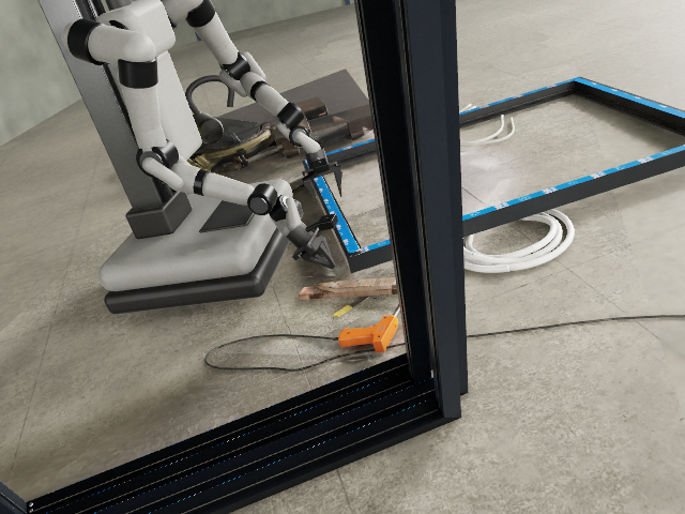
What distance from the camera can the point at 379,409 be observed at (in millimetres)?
1263

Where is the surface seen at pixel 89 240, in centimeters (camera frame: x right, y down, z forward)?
(-98.8, -6.5, 254.7)

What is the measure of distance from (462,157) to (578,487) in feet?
4.78

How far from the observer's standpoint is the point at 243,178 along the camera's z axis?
8.895 feet

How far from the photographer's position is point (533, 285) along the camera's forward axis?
153.7cm

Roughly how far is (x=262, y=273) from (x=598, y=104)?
1469mm

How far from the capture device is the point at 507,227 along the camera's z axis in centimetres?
180.1

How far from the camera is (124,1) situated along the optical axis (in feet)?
5.30

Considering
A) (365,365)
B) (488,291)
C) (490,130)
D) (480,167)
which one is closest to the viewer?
(365,365)

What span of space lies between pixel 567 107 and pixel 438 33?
1974mm

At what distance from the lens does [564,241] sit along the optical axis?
5.363 feet

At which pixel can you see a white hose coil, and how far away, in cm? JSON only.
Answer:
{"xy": [506, 262], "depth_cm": 161.9}

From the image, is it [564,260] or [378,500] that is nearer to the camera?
[378,500]

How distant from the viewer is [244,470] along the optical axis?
3.999ft

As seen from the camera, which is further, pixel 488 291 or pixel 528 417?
pixel 488 291

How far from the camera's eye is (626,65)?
2.70m

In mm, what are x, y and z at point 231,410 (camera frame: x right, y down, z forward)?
(-242, 335, 1423)

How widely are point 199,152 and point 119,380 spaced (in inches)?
58.87

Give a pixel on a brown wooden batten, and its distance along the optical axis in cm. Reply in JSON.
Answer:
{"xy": [367, 286], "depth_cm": 166.2}
